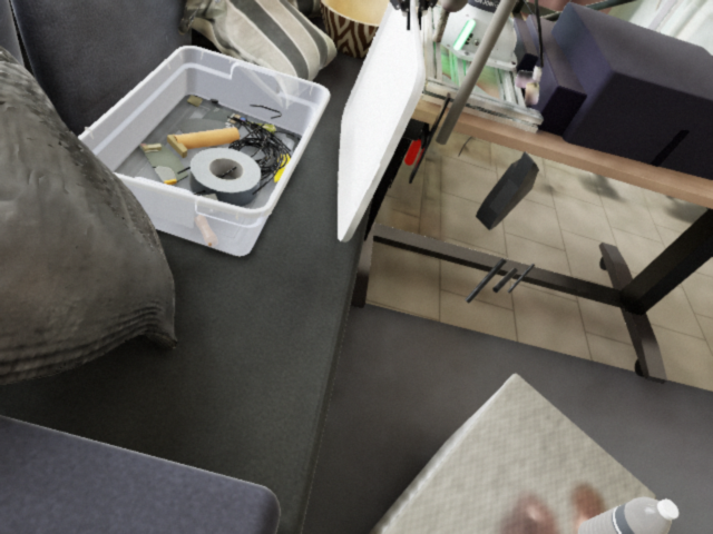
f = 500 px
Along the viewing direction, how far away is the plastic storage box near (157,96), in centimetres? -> 119.5 cm
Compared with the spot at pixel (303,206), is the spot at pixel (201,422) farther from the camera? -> no
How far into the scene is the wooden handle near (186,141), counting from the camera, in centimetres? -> 120.2 cm
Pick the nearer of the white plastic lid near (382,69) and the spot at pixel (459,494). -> the spot at pixel (459,494)
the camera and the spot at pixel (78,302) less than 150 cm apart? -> yes
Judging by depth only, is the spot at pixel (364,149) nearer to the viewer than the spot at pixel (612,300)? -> yes
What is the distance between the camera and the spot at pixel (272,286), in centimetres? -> 102.3 cm
